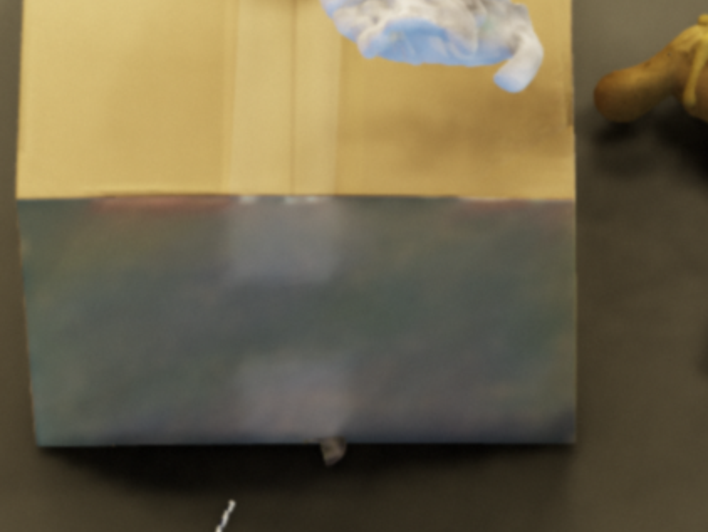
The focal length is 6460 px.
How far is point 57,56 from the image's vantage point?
417.3cm

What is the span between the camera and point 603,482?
4.284 metres

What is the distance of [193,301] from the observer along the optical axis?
13.729ft

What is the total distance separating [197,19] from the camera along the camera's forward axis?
13.743 feet

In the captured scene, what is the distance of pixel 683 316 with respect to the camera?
4.366m

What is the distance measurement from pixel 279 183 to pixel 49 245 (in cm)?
15.7

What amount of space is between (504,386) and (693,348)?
16.4 cm

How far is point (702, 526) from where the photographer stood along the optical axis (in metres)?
4.261

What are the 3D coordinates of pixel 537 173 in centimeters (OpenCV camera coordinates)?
(11.7, -5.9, 410.7)

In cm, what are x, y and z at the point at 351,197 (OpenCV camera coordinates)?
(-0.2, -4.4, 409.8)

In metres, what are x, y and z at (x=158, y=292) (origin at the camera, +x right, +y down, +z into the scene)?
(-0.127, 0.017, 4.178)

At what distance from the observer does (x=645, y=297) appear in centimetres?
437.6

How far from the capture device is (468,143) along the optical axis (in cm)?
412.2

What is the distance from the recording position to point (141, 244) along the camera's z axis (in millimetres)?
4138
